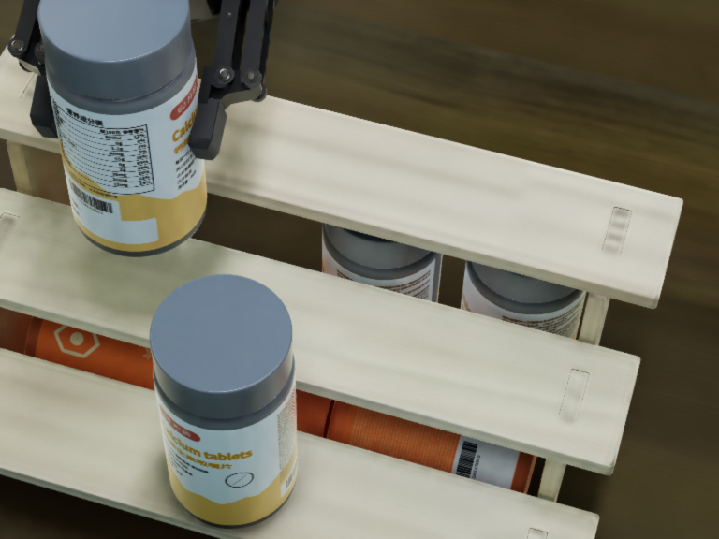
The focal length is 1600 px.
The camera is separated from the grey capped bottle at pixel (236, 483) by 617 mm.
Pixel (339, 241) sits 671 mm from the camera.
The range from the camera to pixel (206, 443) is 592 mm.
The depth of pixel (230, 229) is 797 mm.
Measured from the camera, pixel (0, 76) is 691 mm away.
Measured in 3D, the distance from pixel (0, 76) to the grey capped bottle at pixel (236, 483) is 211 mm.
The camera is separated from pixel (120, 204) by 591 mm.
